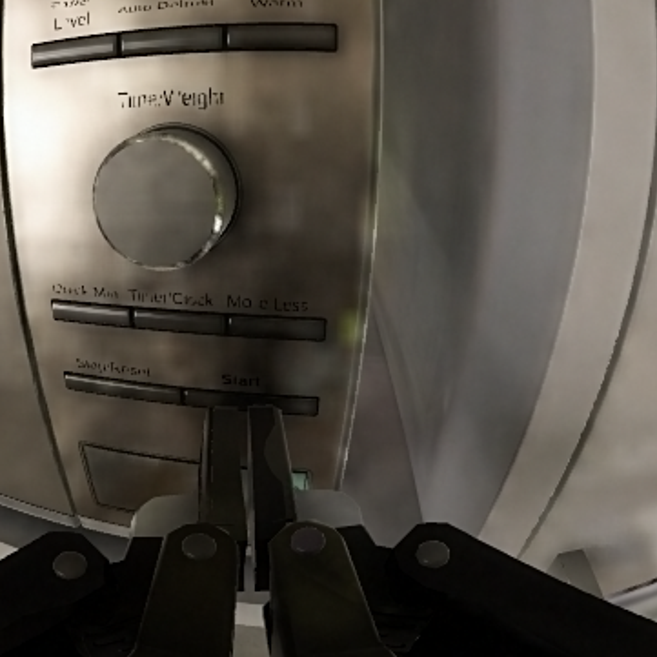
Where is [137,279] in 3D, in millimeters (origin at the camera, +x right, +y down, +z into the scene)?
(-43, -11, 96)

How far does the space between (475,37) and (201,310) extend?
0.124 metres

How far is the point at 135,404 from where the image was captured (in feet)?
0.367

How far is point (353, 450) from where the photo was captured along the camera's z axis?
21.8cm

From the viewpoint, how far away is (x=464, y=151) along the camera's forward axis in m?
0.150

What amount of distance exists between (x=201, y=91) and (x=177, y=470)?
0.101 metres

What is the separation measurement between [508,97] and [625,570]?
18.4 cm

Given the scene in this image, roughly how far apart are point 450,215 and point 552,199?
0.079 metres

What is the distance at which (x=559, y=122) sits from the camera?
86 mm

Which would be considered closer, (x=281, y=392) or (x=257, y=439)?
(x=257, y=439)

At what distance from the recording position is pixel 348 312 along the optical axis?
10.2cm

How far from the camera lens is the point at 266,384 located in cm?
11.0

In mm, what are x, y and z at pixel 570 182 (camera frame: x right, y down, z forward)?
(53, -28, 85)

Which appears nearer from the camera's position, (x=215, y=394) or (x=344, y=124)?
(x=344, y=124)

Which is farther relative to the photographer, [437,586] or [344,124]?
[344,124]

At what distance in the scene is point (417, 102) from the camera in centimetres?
21.2

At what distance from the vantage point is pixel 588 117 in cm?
7.4
